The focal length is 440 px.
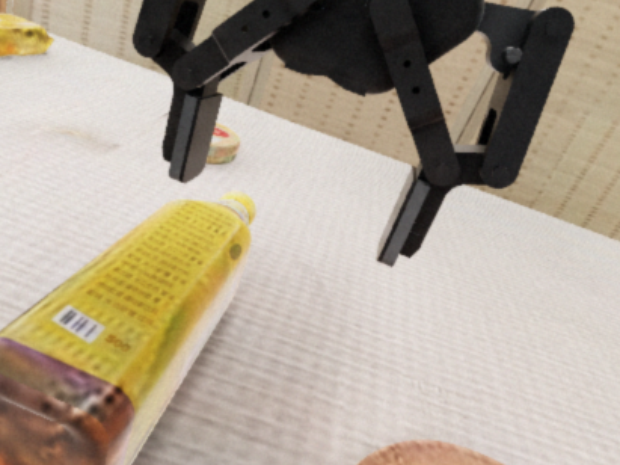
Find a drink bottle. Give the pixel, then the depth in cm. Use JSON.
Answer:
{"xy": [53, 405], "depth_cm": 14.0}

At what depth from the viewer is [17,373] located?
14.1 cm

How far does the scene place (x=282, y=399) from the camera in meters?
0.239

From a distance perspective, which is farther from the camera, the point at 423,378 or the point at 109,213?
the point at 109,213

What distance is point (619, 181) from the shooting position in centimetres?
102.7

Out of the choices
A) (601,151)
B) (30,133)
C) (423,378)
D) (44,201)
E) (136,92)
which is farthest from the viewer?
(601,151)

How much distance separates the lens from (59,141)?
39.1 centimetres

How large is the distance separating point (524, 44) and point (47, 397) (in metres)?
0.185

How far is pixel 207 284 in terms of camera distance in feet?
0.678

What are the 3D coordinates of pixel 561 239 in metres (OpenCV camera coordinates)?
(0.346, 0.007, 0.618)

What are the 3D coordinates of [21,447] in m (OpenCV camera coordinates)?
(-0.097, 0.071, 0.154)

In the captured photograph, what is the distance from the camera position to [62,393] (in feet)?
0.462

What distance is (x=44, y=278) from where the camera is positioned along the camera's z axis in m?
0.252

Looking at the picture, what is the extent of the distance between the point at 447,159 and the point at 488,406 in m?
0.197

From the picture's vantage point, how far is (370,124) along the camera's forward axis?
3.493ft

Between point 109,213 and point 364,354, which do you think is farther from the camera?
point 109,213

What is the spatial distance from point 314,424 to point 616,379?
270mm

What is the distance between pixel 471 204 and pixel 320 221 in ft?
0.956
